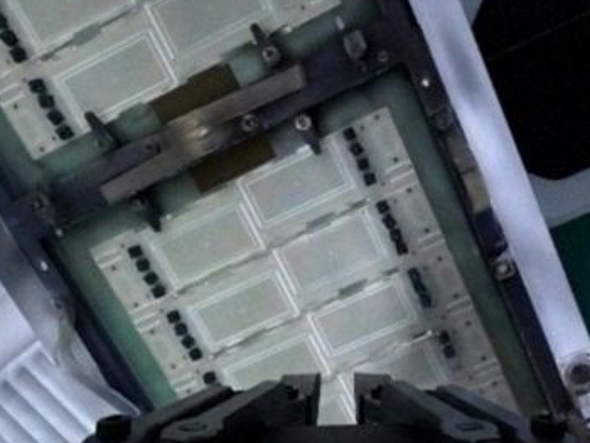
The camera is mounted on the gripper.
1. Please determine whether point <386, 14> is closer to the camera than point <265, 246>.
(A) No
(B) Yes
B
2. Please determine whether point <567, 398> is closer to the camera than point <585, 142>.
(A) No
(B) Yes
B
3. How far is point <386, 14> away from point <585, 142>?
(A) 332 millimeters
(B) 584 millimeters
B
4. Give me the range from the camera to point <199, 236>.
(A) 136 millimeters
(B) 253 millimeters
B
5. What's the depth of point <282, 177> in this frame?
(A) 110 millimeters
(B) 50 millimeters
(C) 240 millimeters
C
